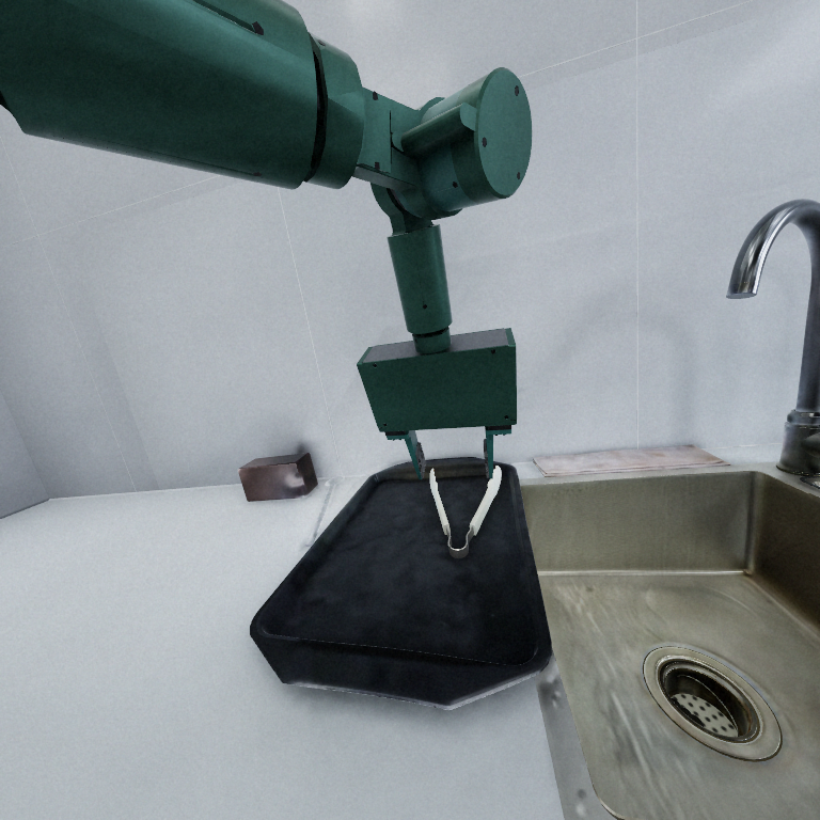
(1) Estimate the dark brown box's real width, not how big it looks in the image.
Solution: Around 92 millimeters
(2) Determine the distance from the sink drain located at <766, 743> to the strainer basket located at <710, 697>.
Solution: Around 76 millimeters
